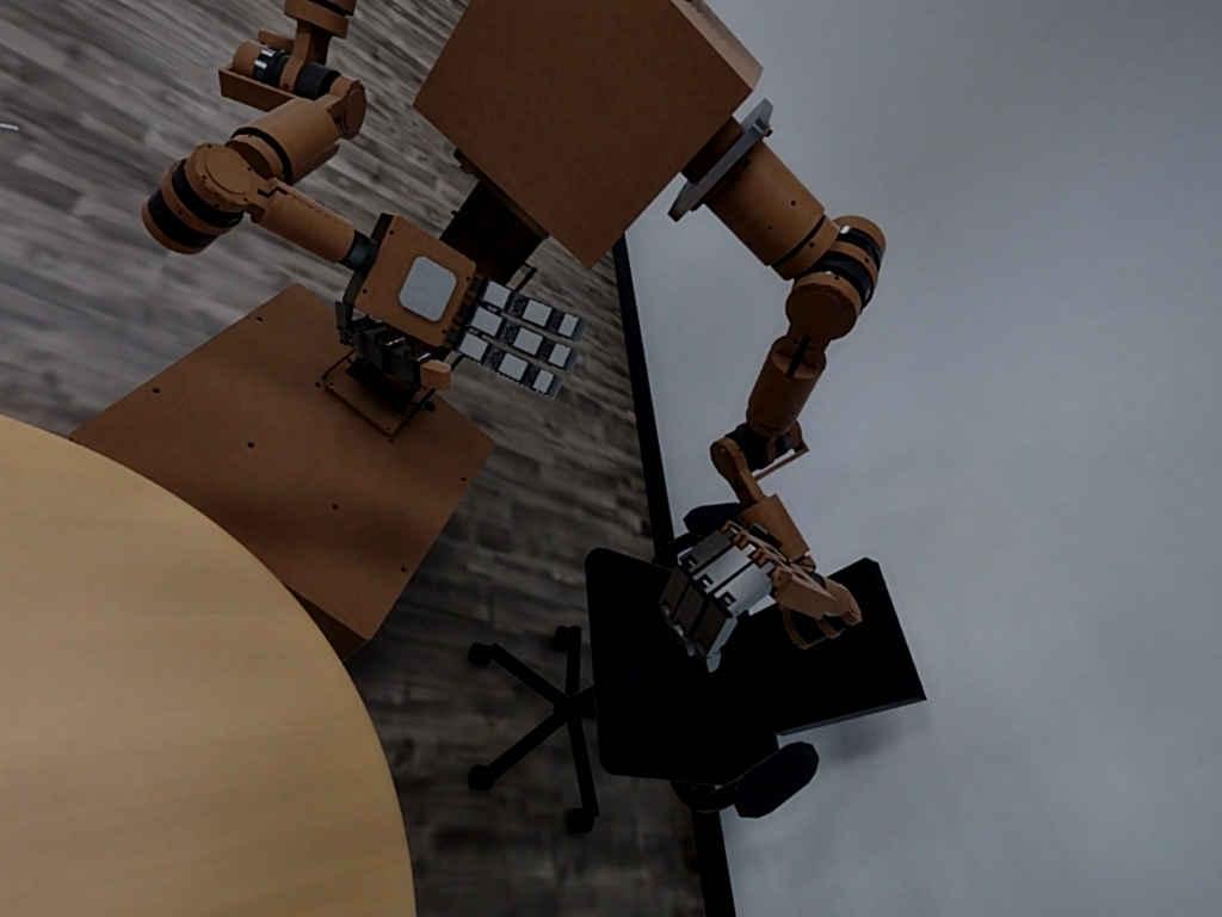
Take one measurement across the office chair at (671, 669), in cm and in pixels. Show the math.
Actual size ≈ 53.3 cm
Edge pixels: (625, 554), (727, 806)
Size in the image = sqrt((727 - 625)^2 + (806 - 554)^2) = 272 px
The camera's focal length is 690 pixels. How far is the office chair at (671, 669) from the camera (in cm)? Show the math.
Distance from the camera = focal length * actual size / size in the image = 690 * 53.3 / 272 = 135.2 cm
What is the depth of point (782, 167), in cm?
85.5
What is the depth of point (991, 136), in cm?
187.5
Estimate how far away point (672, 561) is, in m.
2.298
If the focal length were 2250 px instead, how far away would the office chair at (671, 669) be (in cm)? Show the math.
Distance from the camera = focal length * actual size / size in the image = 2250 * 53.3 / 272 = 440.9 cm
